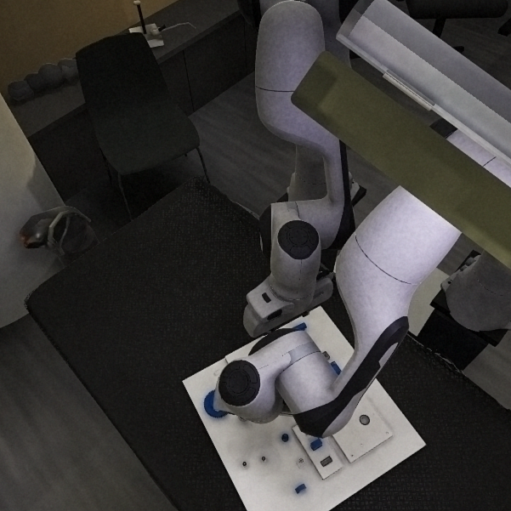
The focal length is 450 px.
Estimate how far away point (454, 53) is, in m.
0.30
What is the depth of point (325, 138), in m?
0.72
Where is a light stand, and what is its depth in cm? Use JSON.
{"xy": [405, 161], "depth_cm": 32.8}
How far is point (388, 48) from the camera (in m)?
0.31
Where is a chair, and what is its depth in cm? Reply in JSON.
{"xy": [142, 106], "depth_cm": 213.5}
